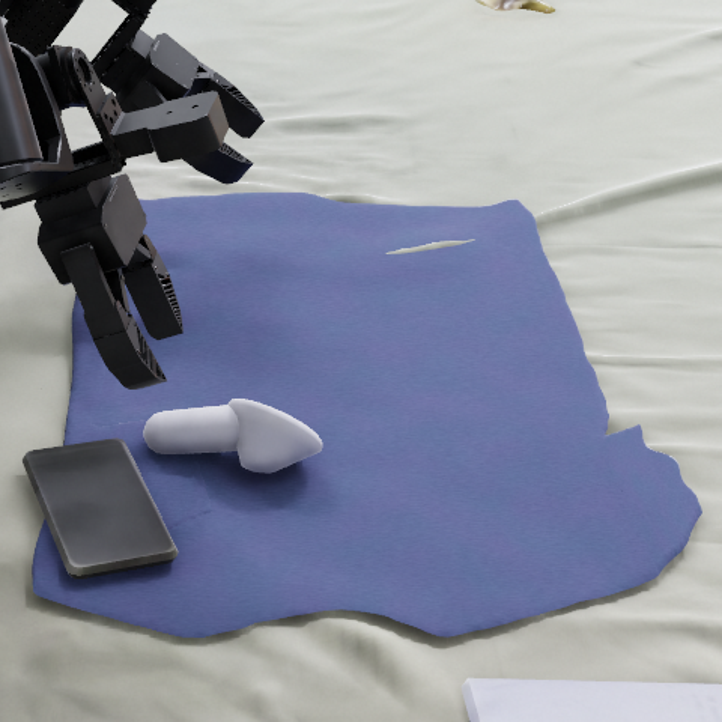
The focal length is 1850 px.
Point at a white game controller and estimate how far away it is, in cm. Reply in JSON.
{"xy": [241, 432], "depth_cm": 141.6}
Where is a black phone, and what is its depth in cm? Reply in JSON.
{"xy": [81, 522], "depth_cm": 134.8}
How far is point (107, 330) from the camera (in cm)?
133.4
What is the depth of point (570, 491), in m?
1.425
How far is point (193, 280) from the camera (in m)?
1.687
